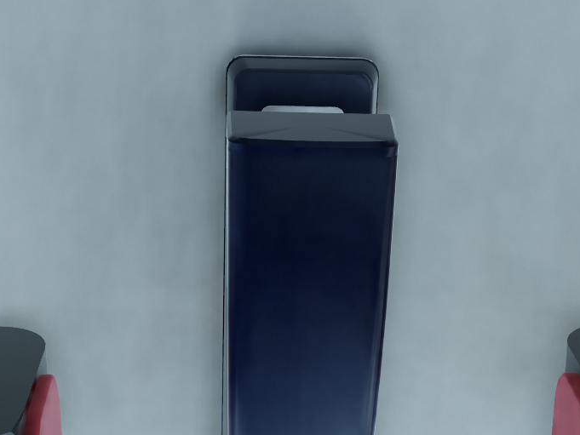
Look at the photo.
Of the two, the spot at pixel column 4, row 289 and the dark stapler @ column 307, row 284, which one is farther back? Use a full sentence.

Between the spot at pixel column 4, row 289 and the dark stapler @ column 307, row 284, the one lying at greater depth is the spot at pixel column 4, row 289.

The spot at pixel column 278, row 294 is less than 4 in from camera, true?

no

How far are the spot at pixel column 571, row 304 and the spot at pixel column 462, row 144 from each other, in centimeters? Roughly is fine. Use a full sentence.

A straight line from the spot at pixel column 571, row 304 to the spot at pixel column 462, row 144 would be 5 cm long.

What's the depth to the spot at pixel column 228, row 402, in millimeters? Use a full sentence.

The range from the camera to the spot at pixel column 228, row 402 is 165 mm.

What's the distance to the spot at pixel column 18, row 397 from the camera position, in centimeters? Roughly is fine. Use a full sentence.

From where the picture was taken, the spot at pixel column 18, row 397 is about 17 cm away.

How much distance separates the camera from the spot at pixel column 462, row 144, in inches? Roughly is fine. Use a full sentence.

The camera sees the spot at pixel column 462, row 144 at a depth of 8 in.

